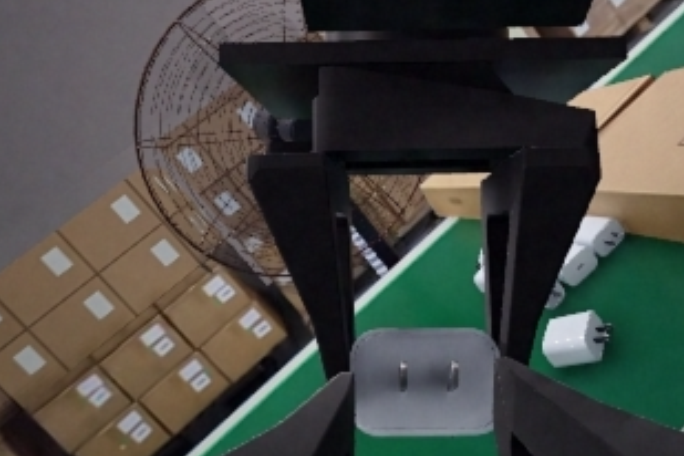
[request] does the gripper need to shift left to line up with the white charger plug at (574, 344)
(yes/no)
[reply] No.
[request] Camera distance of the white charger plug at (574, 344)? Answer in cm.
[reply] 45.0 centimeters.
